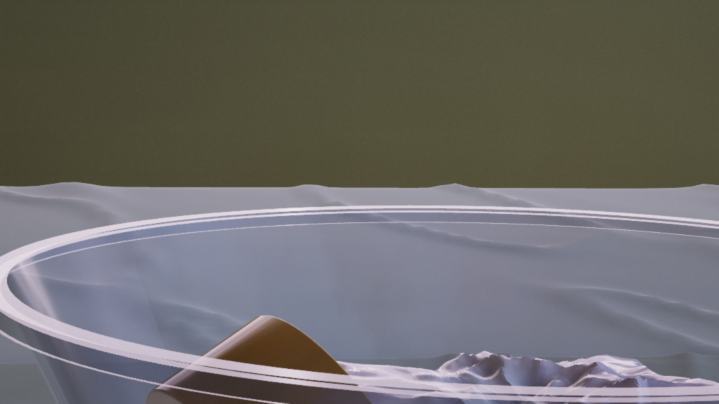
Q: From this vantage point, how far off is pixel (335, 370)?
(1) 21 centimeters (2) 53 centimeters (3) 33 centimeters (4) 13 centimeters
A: (2)
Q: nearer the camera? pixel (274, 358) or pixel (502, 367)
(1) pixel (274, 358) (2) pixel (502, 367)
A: (1)
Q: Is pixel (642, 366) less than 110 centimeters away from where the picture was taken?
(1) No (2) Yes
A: (2)
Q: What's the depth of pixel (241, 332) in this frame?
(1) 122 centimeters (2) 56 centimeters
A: (2)
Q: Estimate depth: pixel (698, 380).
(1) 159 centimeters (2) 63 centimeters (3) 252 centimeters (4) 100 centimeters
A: (2)
